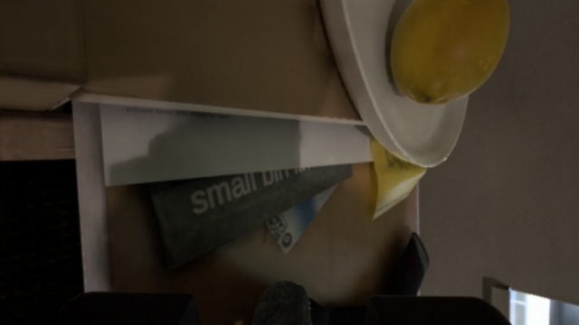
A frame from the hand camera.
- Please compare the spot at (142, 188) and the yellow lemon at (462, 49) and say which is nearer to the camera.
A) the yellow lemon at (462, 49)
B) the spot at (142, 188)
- B
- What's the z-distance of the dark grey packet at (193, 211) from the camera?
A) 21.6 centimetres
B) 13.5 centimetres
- B
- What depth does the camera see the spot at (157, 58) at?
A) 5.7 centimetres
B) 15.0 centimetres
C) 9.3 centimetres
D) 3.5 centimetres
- C
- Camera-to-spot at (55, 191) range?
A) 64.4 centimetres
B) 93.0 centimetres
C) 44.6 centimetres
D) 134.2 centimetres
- A
